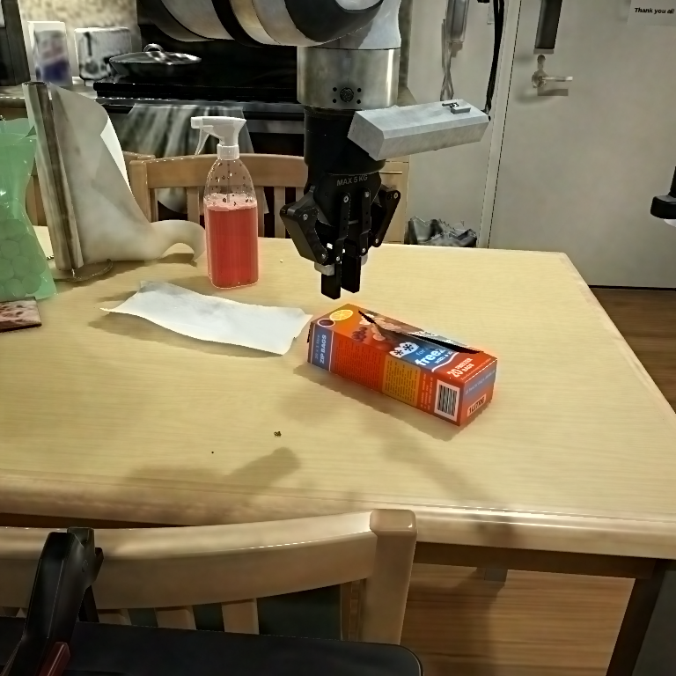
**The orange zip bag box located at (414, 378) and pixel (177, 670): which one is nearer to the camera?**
pixel (177, 670)

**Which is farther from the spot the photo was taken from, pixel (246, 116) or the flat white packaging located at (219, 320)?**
pixel (246, 116)

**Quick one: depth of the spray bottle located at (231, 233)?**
roughly 1.019 metres

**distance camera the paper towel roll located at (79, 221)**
roughly 1.098 metres

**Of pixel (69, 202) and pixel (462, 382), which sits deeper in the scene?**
pixel (69, 202)

